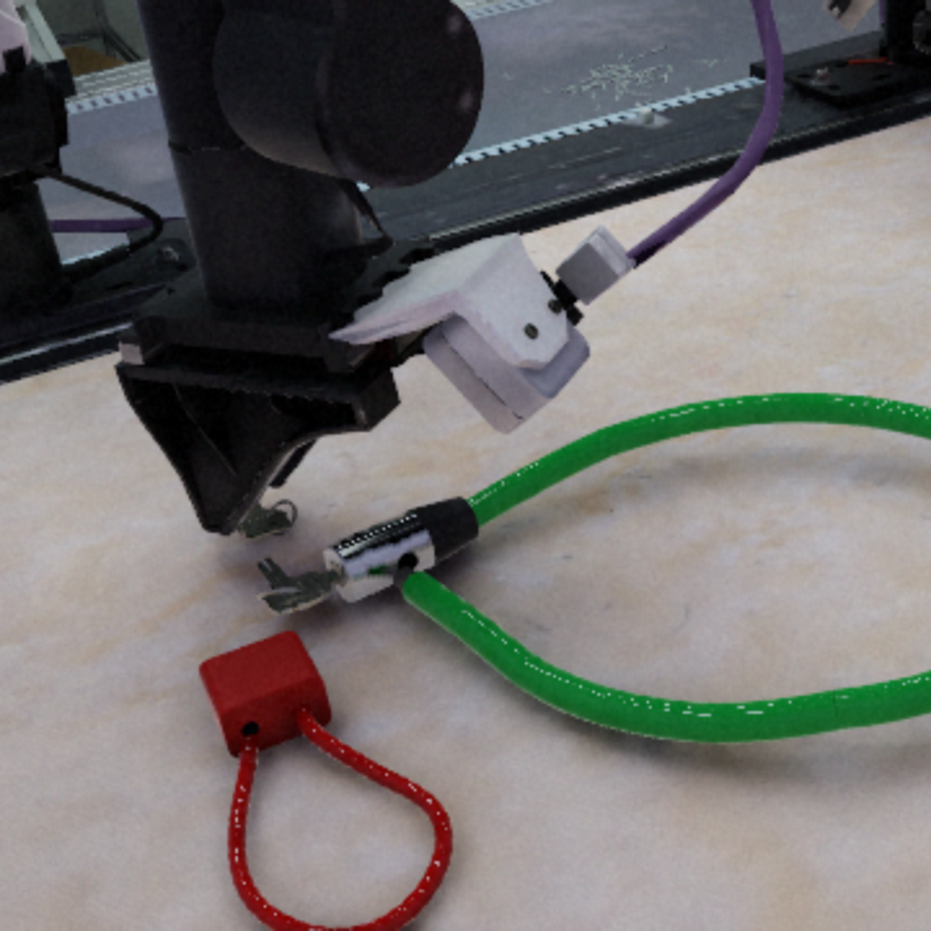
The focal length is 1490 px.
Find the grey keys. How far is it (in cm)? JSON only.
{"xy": [301, 596], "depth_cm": 52.3}
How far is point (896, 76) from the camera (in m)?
0.962
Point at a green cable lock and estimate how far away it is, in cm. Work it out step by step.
Pixel: (402, 536)
Edge pixels: (339, 574), (475, 514)
Apparent size = √((475 − 339)² + (574 − 514)²) = 149 px
Actual size ≈ 5.5 cm
Depth = focal length × actual size ÷ apparent size = 1490 × 5.5 ÷ 149 = 55.0 cm
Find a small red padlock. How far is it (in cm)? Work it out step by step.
Pixel: (252, 686)
Edge pixels: (212, 712), (320, 674)
Apparent size = √((320 − 212)² + (712 − 674)²) = 114 px
Actual size ≈ 3.5 cm
Depth = focal length × actual size ÷ apparent size = 1490 × 3.5 ÷ 114 = 45.7 cm
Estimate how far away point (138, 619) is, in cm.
54.7
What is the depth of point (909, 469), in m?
0.572
